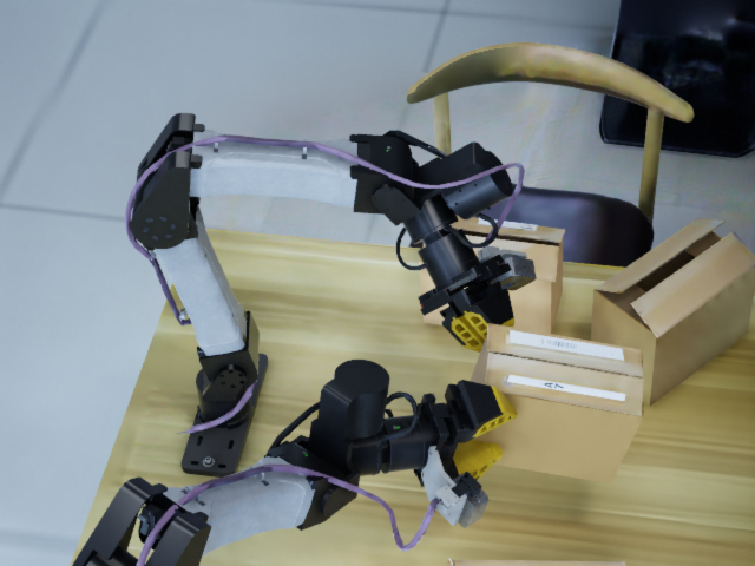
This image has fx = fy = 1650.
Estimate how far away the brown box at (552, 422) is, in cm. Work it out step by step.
Real size ≈ 15.6 cm
Edges: (544, 472), (567, 337)
Apparent size = √((567 − 544)² + (472 − 337)²) = 137 px
Depth = focal length × real size / apparent size = 1650 × 15.6 / 137 = 187.9 cm
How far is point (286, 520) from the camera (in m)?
1.61
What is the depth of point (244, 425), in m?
2.08
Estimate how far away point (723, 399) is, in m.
2.09
